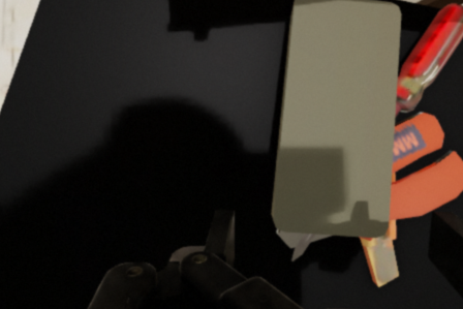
- sideways and vertical correction to aim the gripper at the cutters at pixel (379, 260)?
- right 0.068 m; down 0.089 m
- Must the jaws be moved left so they line up with the red handled screwdriver at pixel (450, 36)? Write 1 for yes and 0 for no.
- 0
- To get my fingers lined up with the grey rectangular box at pixel (356, 161), which way and how far do I move sideways?
- right 0.034 m
- Measure the sideways offset of the orange handled pliers at pixel (423, 193) from the jaws.
- right 0.098 m
- Is point (252, 118) less than 0.2 m from the gripper's fingertips? Write 1 for yes and 0 for no.
- 1
